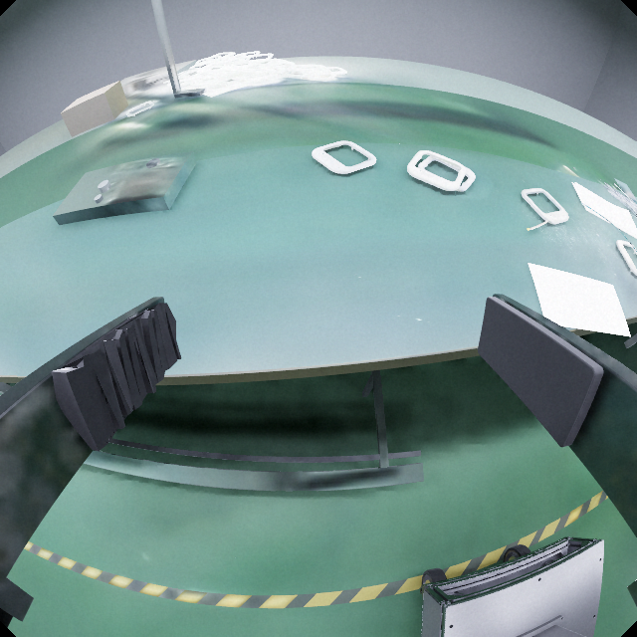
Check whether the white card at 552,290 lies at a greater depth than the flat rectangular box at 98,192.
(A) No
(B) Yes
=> A
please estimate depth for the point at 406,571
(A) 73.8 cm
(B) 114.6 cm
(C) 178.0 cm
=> A
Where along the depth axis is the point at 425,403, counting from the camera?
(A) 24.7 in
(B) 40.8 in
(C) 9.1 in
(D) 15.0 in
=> B
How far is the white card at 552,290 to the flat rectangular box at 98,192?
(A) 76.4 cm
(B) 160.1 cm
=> A
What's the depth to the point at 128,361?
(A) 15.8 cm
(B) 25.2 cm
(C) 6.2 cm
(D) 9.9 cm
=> C
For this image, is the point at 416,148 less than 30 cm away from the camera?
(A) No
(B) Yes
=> A
